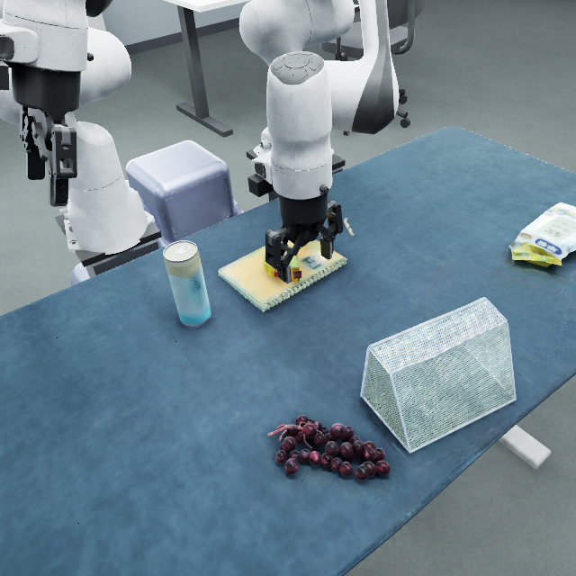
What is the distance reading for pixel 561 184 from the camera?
46.32 inches

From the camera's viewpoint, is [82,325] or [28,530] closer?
[28,530]

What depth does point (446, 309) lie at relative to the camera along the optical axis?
893mm

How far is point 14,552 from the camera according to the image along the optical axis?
2.030 feet

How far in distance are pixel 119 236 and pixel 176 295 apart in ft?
0.911

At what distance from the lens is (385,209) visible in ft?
3.734

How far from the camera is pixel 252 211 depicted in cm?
116.0

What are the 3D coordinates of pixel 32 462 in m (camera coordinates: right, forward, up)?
(-0.351, 0.709, -0.240)

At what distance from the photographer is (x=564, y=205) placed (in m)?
1.044

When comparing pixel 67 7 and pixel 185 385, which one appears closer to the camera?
pixel 67 7

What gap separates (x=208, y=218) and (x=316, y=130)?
2.290ft

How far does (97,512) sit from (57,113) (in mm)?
492

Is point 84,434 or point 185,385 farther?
point 185,385

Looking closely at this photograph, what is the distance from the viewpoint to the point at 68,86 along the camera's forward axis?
60.4cm

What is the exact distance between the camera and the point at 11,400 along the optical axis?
792mm

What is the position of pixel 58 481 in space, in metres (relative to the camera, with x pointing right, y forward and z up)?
(-0.304, 0.685, -0.258)

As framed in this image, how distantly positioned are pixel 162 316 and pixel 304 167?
0.390 meters

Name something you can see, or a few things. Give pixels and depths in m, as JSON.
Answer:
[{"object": "mesh container", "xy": [472, 337], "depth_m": 0.703}]
